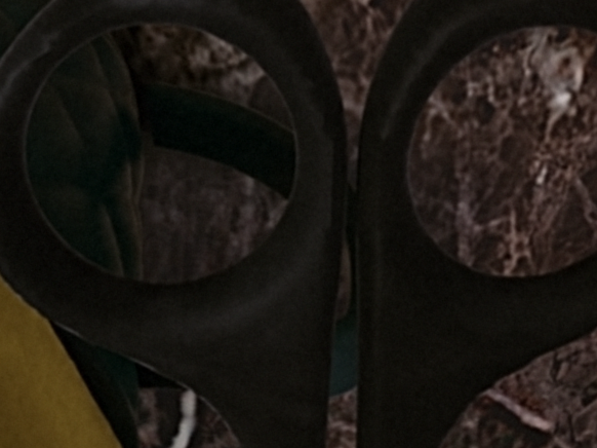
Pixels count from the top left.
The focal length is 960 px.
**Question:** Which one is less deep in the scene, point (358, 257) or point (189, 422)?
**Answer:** point (358, 257)

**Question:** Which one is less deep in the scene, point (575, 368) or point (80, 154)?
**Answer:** point (80, 154)

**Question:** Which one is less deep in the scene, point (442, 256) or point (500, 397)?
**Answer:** point (442, 256)

